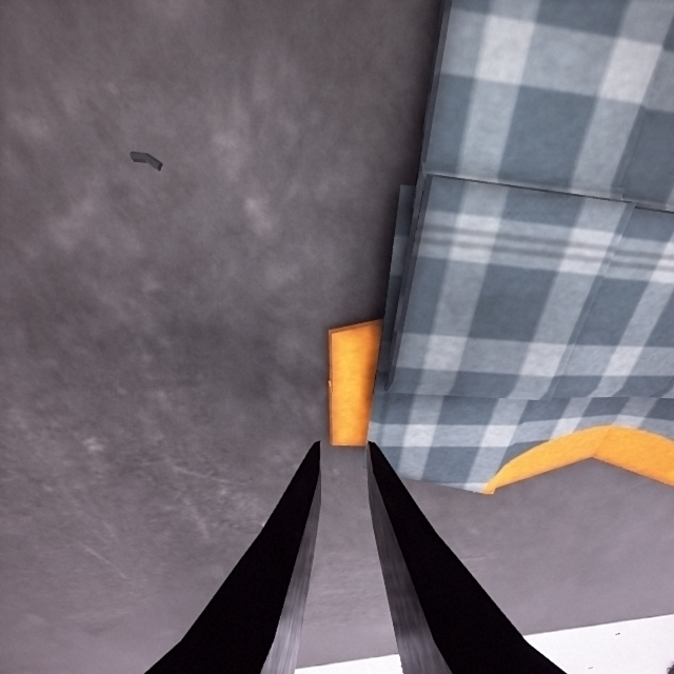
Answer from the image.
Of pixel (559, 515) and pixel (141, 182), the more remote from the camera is pixel (559, 515).
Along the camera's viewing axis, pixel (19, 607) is 17 centimeters out.
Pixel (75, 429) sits 12 centimeters from the camera.
